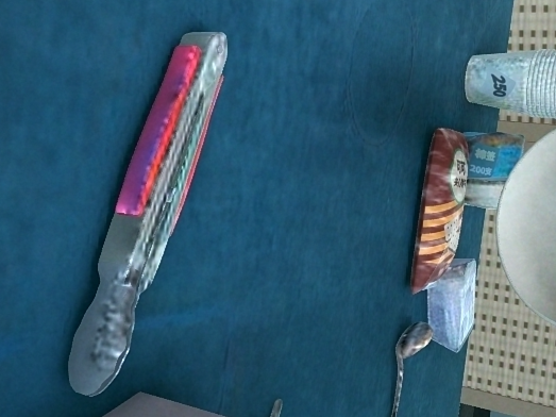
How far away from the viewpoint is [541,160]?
48.9 centimetres

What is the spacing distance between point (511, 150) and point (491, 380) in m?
0.740

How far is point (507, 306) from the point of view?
1453mm

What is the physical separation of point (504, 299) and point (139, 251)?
1.147 m

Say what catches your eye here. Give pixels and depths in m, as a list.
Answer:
- bent spoon [407,347]: 0.817 m
- brown biscuit pack [427,247]: 0.817 m

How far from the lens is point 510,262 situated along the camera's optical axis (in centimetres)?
49.2

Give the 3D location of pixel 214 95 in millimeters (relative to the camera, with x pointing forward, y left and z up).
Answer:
(471, 37, 65)

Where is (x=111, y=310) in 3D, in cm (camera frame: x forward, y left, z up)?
(41.4, 8.4, -5.1)

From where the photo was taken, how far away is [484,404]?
150.5 centimetres

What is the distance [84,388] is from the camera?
1.335 feet

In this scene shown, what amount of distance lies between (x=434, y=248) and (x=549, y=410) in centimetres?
77.3

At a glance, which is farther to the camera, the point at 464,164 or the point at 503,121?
the point at 503,121

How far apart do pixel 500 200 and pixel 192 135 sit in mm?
190

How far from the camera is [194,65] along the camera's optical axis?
45.2 cm

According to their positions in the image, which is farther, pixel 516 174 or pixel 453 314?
pixel 453 314

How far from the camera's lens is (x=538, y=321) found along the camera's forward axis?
1.429 meters

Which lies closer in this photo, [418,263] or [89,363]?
[89,363]

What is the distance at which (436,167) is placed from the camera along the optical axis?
816mm
